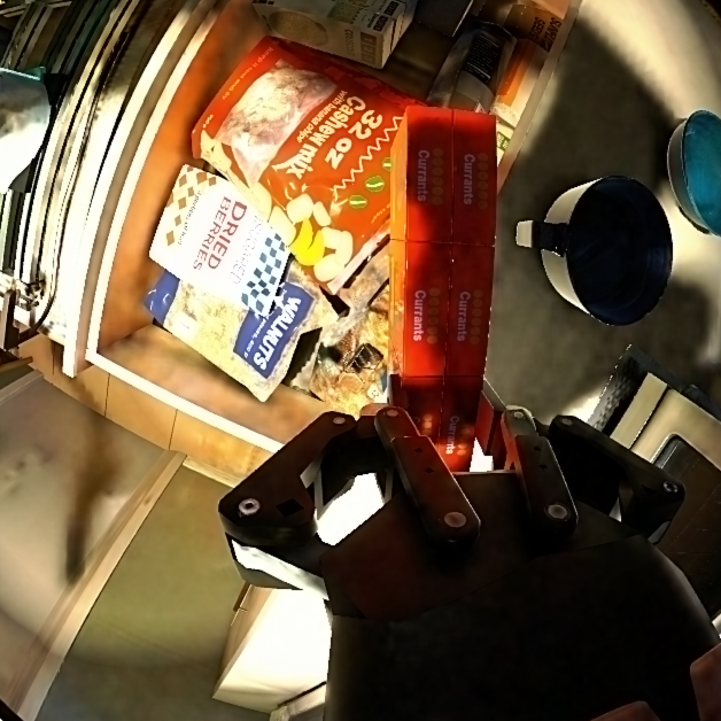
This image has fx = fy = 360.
Going by depth from the camera, is the dark blue container at (621, 245) the nearer one relative to the orange snack bag at (319, 121)?
yes
Quick one: depth of point (451, 206)?
~12.4 cm
What's the distance to the red currant boxes at (437, 240) from the camera position?
~12.8 cm
From the camera, how far is point (278, 675)?
~49.5 cm
Is it point (255, 164) or point (291, 365) that's farther from the camera?
point (291, 365)
